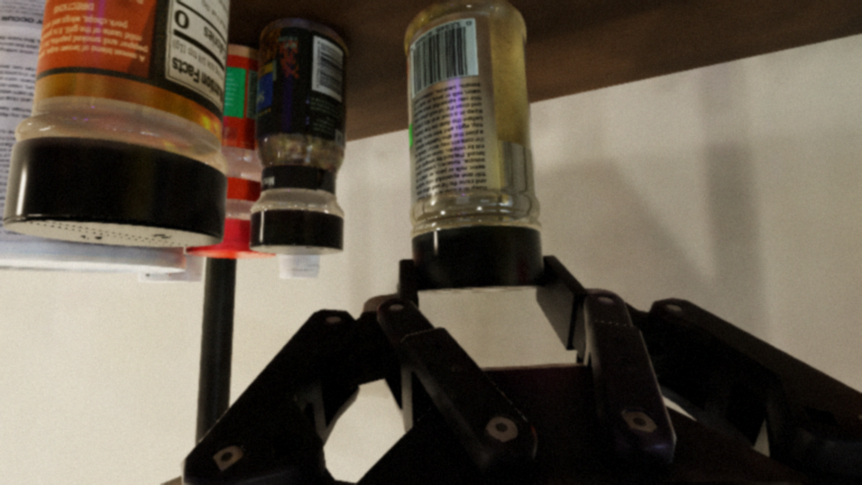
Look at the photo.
Along the gripper's axis, how far is the seasoning shaker seen at (469, 82) ahead of the jaws (centimetres)?
Roughly 0.7 centimeters ahead of the tips.
In the end effector's frame, what displacement reaches the dark spice jar seen at (305, 143) (centimetres)?
The fingertips need to go 8.3 centimeters to the left, 5.0 centimeters up and 7.0 centimeters forward.
in the cam frame, jaws up or down toward the seasoning shaker seen at (469, 82)
Up, in the camera frame.
How far is the seasoning shaker seen at (469, 82) displaced sideways from the gripper fingers (centimetres)?
Roughly 0.4 centimeters to the left for the seasoning shaker seen at (469, 82).
